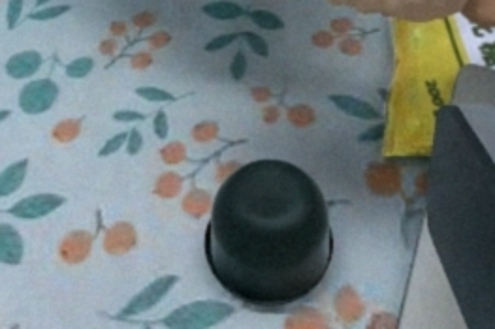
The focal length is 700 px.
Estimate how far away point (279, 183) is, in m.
0.419
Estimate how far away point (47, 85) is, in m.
0.571
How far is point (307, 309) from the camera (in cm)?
44.2
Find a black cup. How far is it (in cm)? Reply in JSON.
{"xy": [273, 209], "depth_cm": 40.8}
